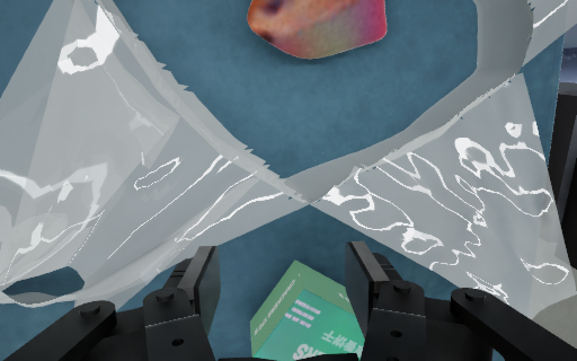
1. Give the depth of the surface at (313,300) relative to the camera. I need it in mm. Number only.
296
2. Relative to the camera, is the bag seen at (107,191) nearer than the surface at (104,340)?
no
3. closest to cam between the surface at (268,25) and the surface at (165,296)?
surface at (165,296)
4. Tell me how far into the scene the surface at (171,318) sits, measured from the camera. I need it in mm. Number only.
97
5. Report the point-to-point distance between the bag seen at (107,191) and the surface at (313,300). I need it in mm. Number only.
169
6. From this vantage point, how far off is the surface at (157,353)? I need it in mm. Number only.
76
